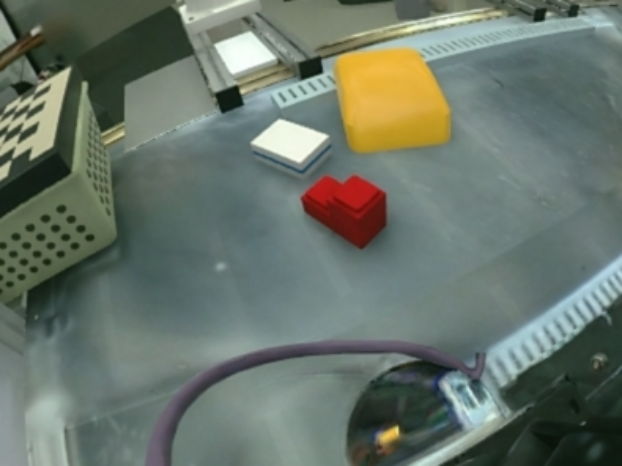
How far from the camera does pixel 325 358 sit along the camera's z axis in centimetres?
24.5

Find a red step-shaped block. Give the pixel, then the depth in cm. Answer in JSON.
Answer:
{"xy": [358, 214], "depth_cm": 26.5}

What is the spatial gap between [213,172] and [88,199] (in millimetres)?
131

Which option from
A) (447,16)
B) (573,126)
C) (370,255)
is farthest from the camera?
(447,16)

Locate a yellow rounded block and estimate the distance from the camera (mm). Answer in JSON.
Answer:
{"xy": [394, 115], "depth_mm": 350}

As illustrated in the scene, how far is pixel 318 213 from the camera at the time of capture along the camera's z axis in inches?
12.00

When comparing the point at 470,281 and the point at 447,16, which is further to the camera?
the point at 447,16

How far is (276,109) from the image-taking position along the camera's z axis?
17.00 inches

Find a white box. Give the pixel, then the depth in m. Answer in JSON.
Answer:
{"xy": [295, 159], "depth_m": 0.335}

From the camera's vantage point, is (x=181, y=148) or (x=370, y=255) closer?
(x=370, y=255)

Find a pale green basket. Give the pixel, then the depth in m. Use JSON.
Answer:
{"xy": [62, 230], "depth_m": 0.295}

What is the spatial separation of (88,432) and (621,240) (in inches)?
18.02

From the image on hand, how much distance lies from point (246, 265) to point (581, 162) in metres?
0.335

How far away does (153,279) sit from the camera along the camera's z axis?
308mm

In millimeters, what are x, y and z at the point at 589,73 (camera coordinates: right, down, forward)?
(391, -229, 410)

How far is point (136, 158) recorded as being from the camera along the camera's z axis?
0.425 m

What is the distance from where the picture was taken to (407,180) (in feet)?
1.084

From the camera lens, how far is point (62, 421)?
236mm

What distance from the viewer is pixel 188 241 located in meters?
0.327

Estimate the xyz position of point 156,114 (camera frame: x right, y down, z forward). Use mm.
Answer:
(-209, -162, 477)

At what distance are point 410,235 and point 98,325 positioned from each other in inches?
10.65
